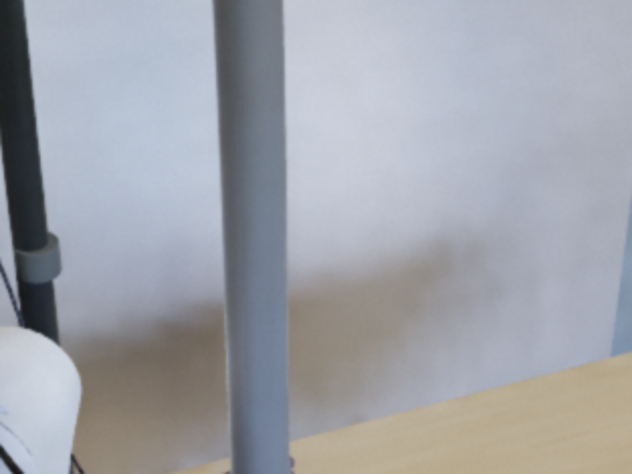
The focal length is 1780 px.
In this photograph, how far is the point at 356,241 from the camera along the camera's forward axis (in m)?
2.430

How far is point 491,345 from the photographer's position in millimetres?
2680

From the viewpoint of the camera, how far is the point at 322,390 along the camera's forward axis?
2536 millimetres

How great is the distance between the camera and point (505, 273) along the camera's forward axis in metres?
2.619

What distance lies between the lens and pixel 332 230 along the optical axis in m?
2.398

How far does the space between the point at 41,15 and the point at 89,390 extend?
54.1 centimetres

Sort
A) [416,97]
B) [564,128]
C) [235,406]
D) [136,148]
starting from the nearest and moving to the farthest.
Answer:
1. [235,406]
2. [136,148]
3. [416,97]
4. [564,128]

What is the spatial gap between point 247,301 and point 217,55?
0.124 m

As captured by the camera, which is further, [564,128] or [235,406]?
[564,128]

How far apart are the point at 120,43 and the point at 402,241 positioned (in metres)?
0.575

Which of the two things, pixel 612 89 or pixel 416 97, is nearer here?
pixel 416 97

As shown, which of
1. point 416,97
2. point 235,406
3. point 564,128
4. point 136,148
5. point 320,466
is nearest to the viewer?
point 235,406

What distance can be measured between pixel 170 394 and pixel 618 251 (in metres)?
0.766

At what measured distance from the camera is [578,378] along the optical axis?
193.1cm

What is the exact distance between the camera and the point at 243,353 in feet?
2.791

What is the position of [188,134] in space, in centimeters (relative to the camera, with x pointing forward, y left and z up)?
(219.6, 15.7, 12.7)

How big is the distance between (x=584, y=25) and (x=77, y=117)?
2.482 feet

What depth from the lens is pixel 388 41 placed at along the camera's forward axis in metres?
2.291

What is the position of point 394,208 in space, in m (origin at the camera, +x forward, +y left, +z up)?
(2.439, -0.108, 0.039)

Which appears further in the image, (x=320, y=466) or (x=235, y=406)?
(x=320, y=466)

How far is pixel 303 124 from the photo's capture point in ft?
7.493

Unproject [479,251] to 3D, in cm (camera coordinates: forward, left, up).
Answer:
(256.7, -23.6, -2.1)

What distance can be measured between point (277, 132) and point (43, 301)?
2.682 ft
